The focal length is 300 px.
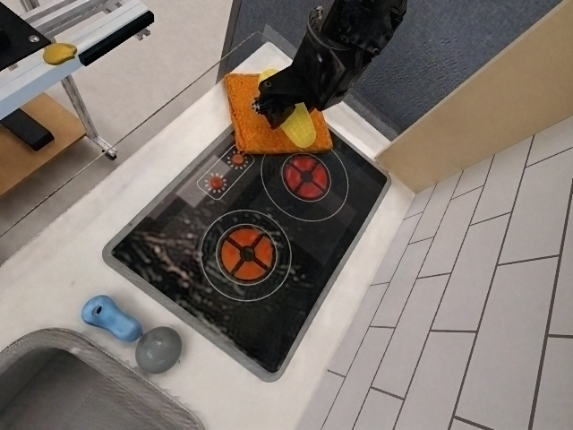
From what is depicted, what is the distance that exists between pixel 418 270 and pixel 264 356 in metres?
0.158

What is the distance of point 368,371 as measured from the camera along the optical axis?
0.769 feet

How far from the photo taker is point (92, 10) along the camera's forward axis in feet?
1.169

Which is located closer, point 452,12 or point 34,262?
point 34,262

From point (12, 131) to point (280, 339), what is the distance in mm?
902

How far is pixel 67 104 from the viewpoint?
0.949 metres

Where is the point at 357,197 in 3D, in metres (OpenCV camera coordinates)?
(0.084, -0.021, 0.354)

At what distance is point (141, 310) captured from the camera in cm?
25.1

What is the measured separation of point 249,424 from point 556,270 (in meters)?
0.246

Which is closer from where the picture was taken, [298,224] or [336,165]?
[298,224]

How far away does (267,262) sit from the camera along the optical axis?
0.965 ft

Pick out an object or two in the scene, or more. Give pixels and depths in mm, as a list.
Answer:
- yellow corn cob (302, 138): 290 mm

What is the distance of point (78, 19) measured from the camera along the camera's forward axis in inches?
13.72

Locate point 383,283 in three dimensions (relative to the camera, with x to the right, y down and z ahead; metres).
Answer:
(0.099, 0.070, 0.306)

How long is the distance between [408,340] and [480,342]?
0.188ft

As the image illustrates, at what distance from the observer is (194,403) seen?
243 mm

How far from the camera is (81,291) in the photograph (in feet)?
0.793

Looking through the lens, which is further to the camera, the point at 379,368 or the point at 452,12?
the point at 452,12
